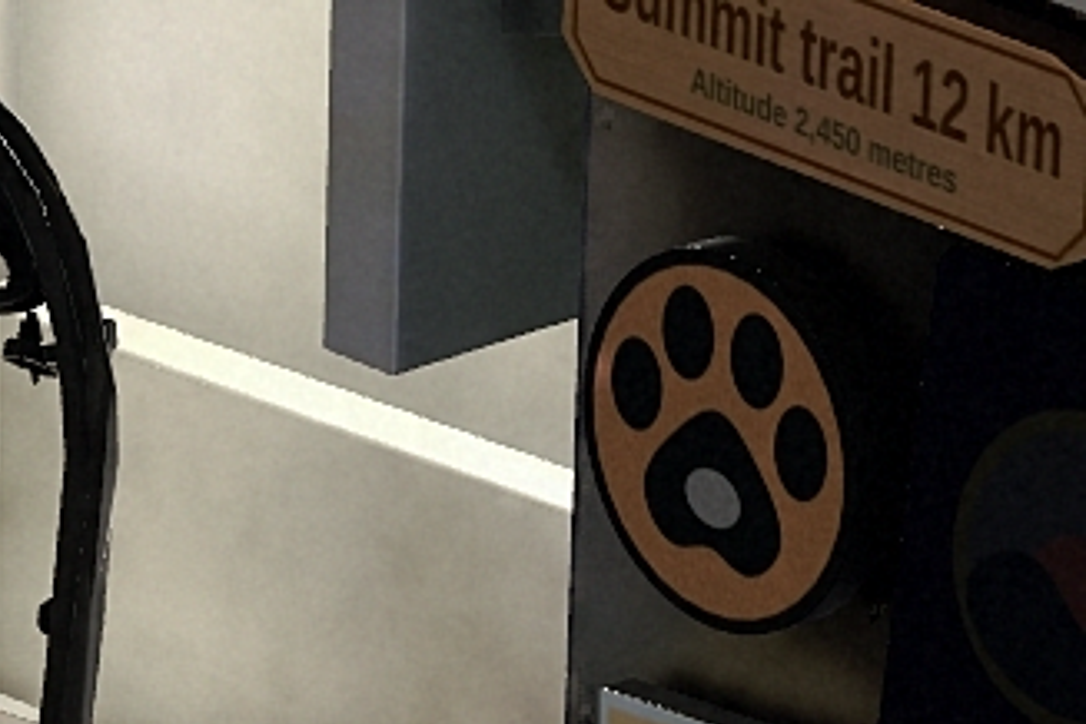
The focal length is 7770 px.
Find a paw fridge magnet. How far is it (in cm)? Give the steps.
Pixel: (772, 446)
Endpoints: (676, 249), (801, 624)
Apparent size = √((801 − 676)² + (624 − 249)²) = 395 px
Real size ≈ 5.9 cm
Distance from the camera = focal length × real size / apparent size = 7770 × 5.9 / 395 = 116.1 cm
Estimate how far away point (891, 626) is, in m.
1.137
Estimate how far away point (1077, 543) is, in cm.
110.4
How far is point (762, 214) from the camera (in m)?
1.155
